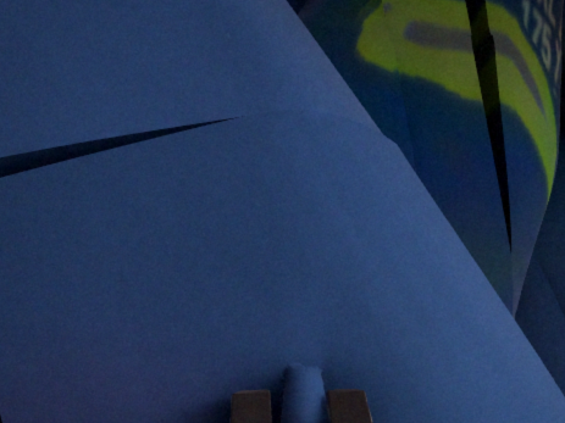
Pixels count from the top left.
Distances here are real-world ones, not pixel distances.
Point (197, 272) and point (550, 67) sit about 31.6 cm from each other.
Along the camera's viewing axis, point (193, 352) is 17.9 cm out.
Point (197, 272) appears at a camera distance of 18.4 cm.
Point (226, 173) sits 19.1 cm from the camera.
As for point (282, 418) and point (503, 371), the farther away is point (503, 371).
